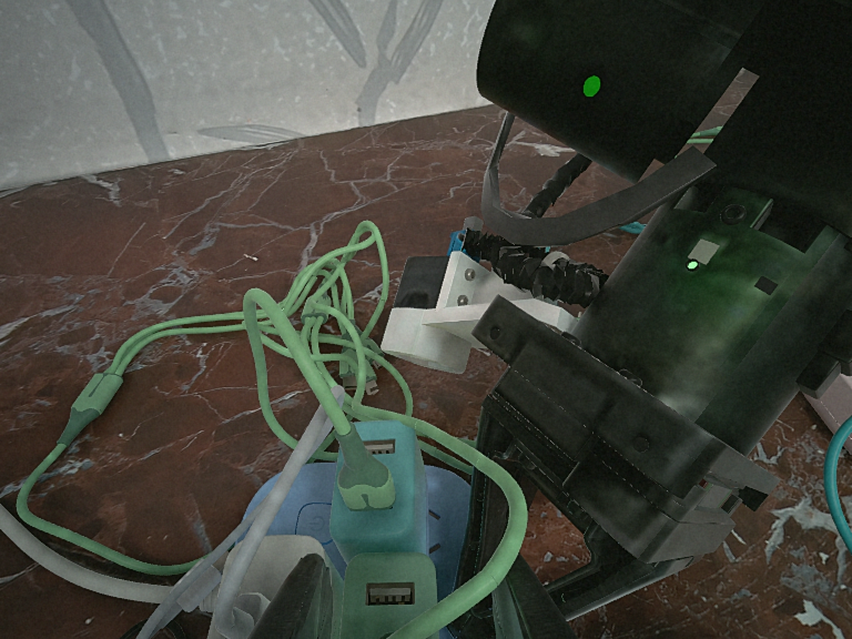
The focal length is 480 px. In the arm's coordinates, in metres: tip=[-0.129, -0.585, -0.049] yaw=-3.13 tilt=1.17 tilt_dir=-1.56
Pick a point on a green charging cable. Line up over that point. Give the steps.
Green charging cable: pixel (354, 457)
Going straight down, the gripper lands at: (412, 618)
Error right in the picture ≈ -0.014 m
Error up in the picture ≈ 0.029 m
Picture right, in the arm's axes = (cos(yaw), sin(yaw)) = (cos(-3.13), sin(-3.13)) = (-1.000, -0.012)
Picture up, in the arm's axes = (-sin(yaw), cos(yaw)) = (0.012, -1.000)
Move = error right × picture right + error up × picture up = -0.014 × (-1.000, -0.012) + 0.029 × (0.012, -1.000) = (0.014, -0.029) m
Goal = tip + move = (-0.129, -0.585) + (0.014, -0.029) = (-0.115, -0.614) m
Length of the move = √(0.014² + (-0.029)²) = 0.032 m
Already lined up (within 0.02 m)? 0.032 ≥ 0.02, so no
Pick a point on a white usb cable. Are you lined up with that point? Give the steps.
White usb cable: pixel (195, 591)
Going straight down, the gripper lands at: (412, 618)
Error right in the picture ≈ -0.079 m
Error up in the picture ≈ 0.020 m
Picture right, in the arm's axes = (cos(yaw), sin(yaw)) = (cos(-3.13), sin(-3.13)) = (-1.000, -0.012)
Picture up, in the arm's axes = (-sin(yaw), cos(yaw)) = (0.012, -1.000)
Move = error right × picture right + error up × picture up = -0.079 × (-1.000, -0.012) + 0.020 × (0.012, -1.000) = (0.079, -0.019) m
Goal = tip + move = (-0.129, -0.585) + (0.079, -0.019) = (-0.050, -0.604) m
Length of the move = √(0.079² + (-0.019)²) = 0.081 m
Lined up (within 0.02 m)? 0.081 ≥ 0.02, so no
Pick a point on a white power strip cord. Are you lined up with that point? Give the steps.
White power strip cord: pixel (46, 555)
Going straight down, the gripper lands at: (412, 618)
Error right in the picture ≈ -0.154 m
Error up in the picture ≈ 0.041 m
Picture right, in the arm's axes = (cos(yaw), sin(yaw)) = (cos(-3.13), sin(-3.13)) = (-1.000, -0.012)
Picture up, in the arm's axes = (-sin(yaw), cos(yaw)) = (0.012, -1.000)
Move = error right × picture right + error up × picture up = -0.154 × (-1.000, -0.012) + 0.041 × (0.012, -1.000) = (0.154, -0.039) m
Goal = tip + move = (-0.129, -0.585) + (0.154, -0.039) = (0.025, -0.624) m
Length of the move = √(0.154² + (-0.039)²) = 0.159 m
Lined up (within 0.02 m)? 0.159 ≥ 0.02, so no
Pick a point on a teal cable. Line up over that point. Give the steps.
Teal cable: pixel (834, 509)
Going straight down, the gripper lands at: (412, 618)
Error right in the picture ≈ 0.146 m
Error up in the picture ≈ 0.029 m
Picture right, in the arm's axes = (cos(yaw), sin(yaw)) = (cos(-3.13), sin(-3.13)) = (-1.000, -0.012)
Picture up, in the arm's axes = (-sin(yaw), cos(yaw)) = (0.012, -1.000)
Move = error right × picture right + error up × picture up = 0.146 × (-1.000, -0.012) + 0.029 × (0.012, -1.000) = (-0.146, -0.031) m
Goal = tip + move = (-0.129, -0.585) + (-0.146, -0.031) = (-0.275, -0.616) m
Length of the move = √((-0.146)² + (-0.031)²) = 0.149 m
Already lined up (within 0.02 m)? 0.149 ≥ 0.02, so no
